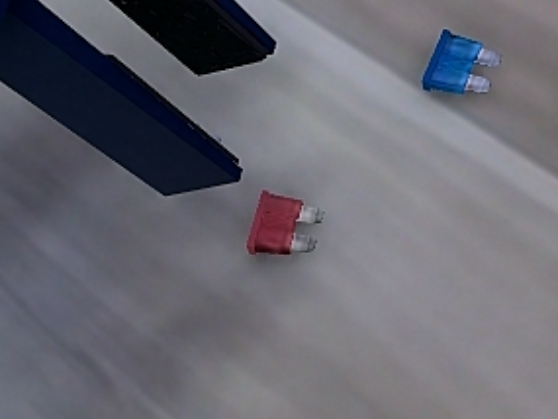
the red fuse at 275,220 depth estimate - 50.2 cm.
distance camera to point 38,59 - 40.8 cm.
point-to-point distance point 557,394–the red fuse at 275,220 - 9.8 cm.
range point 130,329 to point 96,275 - 2.3 cm.
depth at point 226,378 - 48.4 cm.
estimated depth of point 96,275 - 51.4 cm.
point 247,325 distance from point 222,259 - 2.4 cm.
